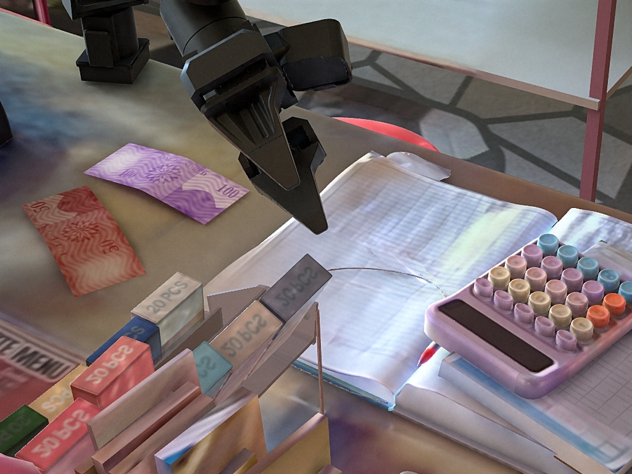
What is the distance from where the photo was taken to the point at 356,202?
44.80 inches

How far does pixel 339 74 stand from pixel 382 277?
20.2cm

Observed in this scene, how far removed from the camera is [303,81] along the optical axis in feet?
3.050

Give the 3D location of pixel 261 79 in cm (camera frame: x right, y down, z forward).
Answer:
(-3.6, -10.5, 83.6)

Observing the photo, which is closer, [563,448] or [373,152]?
[563,448]

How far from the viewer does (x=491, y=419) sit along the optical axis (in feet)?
2.897

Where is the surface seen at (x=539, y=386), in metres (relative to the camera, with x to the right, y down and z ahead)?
(0.156, 0.104, 0.875)

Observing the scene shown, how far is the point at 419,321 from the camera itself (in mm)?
993

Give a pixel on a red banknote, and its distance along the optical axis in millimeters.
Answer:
[85, 253], 1104 millimeters

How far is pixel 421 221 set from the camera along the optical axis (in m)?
1.113

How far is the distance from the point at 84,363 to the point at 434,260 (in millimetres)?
302

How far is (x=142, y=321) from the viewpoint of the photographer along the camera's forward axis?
0.893m

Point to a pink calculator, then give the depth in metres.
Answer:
(537, 312), 0.934 metres

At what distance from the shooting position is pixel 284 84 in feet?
2.816

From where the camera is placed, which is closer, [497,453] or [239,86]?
[239,86]

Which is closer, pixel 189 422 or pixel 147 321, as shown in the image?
pixel 189 422

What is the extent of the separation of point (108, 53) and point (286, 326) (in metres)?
0.606

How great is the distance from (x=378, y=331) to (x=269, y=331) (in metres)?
0.218

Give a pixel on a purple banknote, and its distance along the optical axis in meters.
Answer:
(150, 167), 1.209 meters

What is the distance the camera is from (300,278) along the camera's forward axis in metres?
0.822
